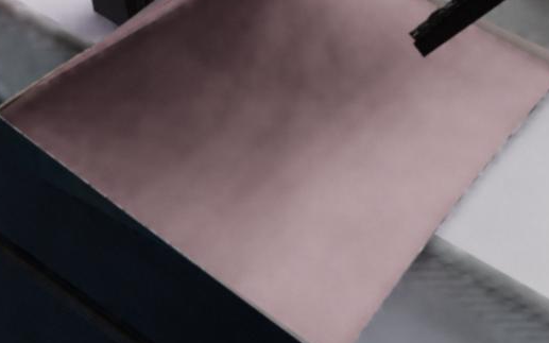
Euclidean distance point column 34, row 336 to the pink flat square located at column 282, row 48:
86.2 cm
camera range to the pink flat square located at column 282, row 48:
44.7 cm
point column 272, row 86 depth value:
42.8 cm
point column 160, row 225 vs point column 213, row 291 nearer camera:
point column 160, row 225
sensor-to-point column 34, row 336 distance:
119.8 cm
